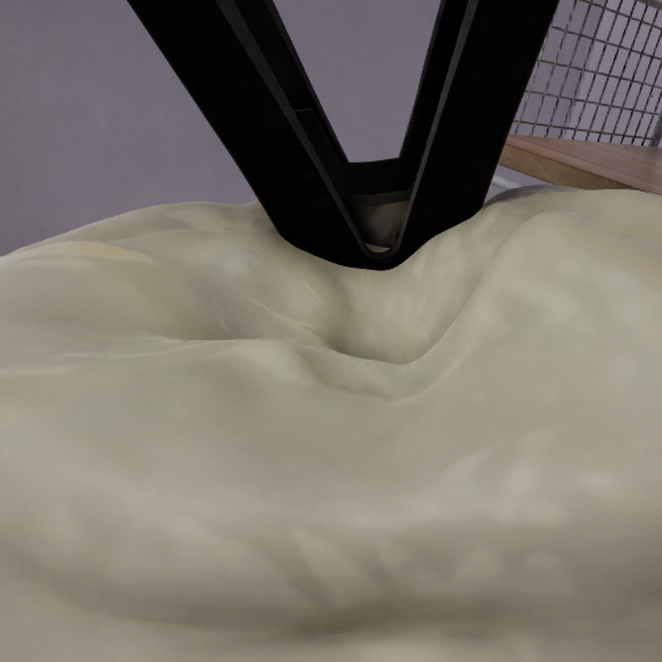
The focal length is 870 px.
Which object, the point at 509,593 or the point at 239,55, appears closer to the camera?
the point at 509,593

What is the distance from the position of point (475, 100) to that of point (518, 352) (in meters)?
0.046

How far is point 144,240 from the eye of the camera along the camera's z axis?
0.392ft

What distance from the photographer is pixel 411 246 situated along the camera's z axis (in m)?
0.128

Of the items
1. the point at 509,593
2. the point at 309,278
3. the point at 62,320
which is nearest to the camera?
the point at 509,593

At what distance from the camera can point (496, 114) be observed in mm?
117

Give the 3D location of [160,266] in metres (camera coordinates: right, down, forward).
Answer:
(-0.022, -0.008, 0.112)

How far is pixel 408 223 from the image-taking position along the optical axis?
0.126 m

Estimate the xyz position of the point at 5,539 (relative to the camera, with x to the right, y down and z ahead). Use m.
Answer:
(-0.027, 0.017, 0.074)

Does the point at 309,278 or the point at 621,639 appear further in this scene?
the point at 309,278

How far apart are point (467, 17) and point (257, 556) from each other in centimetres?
7.9

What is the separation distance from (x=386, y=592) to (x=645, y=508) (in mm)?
21

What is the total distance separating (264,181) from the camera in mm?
124

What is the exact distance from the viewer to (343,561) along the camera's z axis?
0.069 m

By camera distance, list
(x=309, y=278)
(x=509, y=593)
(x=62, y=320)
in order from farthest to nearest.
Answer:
(x=309, y=278) → (x=62, y=320) → (x=509, y=593)

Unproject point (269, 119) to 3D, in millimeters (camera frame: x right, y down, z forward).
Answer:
(-8, -29, 118)

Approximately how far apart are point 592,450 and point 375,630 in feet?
0.077

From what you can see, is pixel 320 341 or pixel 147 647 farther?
pixel 320 341

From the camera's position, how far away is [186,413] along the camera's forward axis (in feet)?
0.257

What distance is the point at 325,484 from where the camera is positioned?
0.236 ft

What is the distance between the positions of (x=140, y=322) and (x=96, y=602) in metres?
0.039

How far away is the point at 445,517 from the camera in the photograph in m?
0.068
